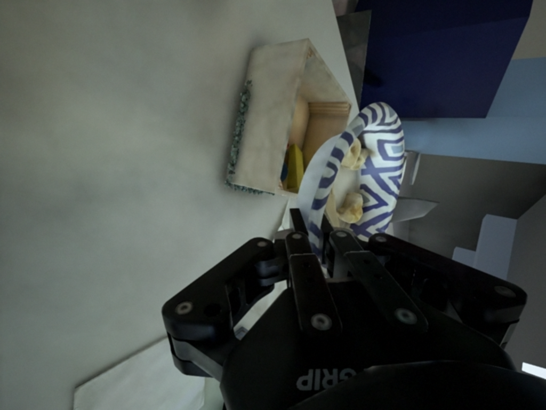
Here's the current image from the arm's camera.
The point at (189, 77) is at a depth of 18.9 cm.
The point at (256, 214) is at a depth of 29.9 cm.
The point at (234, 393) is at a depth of 6.1 cm.
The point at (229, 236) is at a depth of 26.7 cm.
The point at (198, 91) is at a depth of 19.8 cm.
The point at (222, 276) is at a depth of 9.8 cm.
